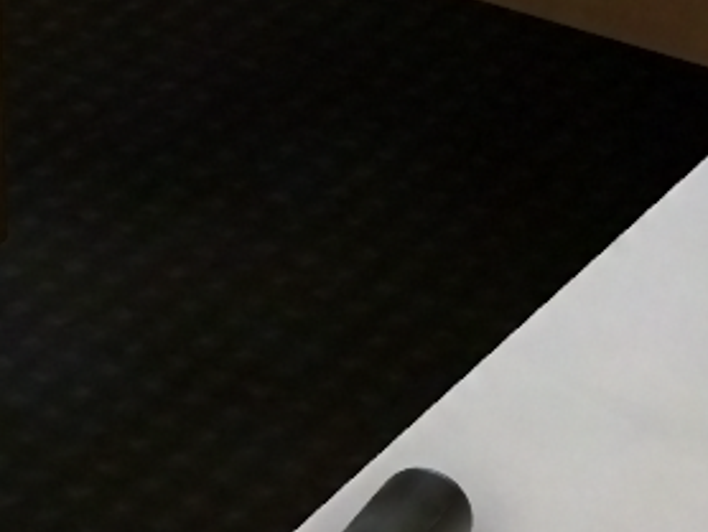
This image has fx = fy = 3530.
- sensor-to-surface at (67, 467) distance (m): 1.88
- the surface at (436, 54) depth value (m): 2.30
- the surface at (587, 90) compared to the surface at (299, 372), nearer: surface at (299, 372)
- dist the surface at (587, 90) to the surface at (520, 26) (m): 0.10
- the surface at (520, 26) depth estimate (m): 2.34
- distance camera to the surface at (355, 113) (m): 2.23
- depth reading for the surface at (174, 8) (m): 2.35
